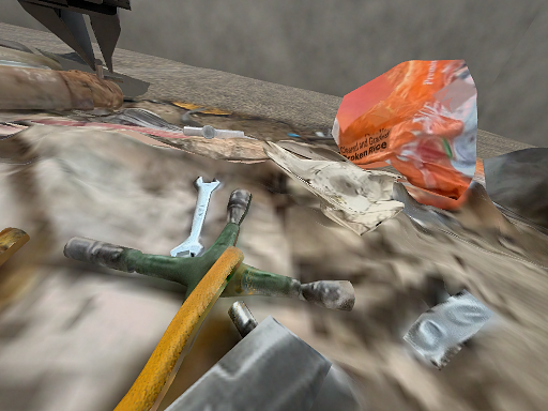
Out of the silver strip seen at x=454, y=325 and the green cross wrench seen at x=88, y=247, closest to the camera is the green cross wrench.
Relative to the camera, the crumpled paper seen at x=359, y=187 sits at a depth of 309 mm.
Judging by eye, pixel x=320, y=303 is 157 mm from the camera.
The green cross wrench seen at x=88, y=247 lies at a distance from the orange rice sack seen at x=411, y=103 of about 507 mm.
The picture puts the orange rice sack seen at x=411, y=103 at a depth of 403 mm.
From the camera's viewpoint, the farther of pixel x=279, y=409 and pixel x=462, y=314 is pixel x=462, y=314.
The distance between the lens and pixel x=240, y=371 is 83 mm.
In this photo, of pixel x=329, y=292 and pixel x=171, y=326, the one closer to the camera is pixel x=171, y=326.
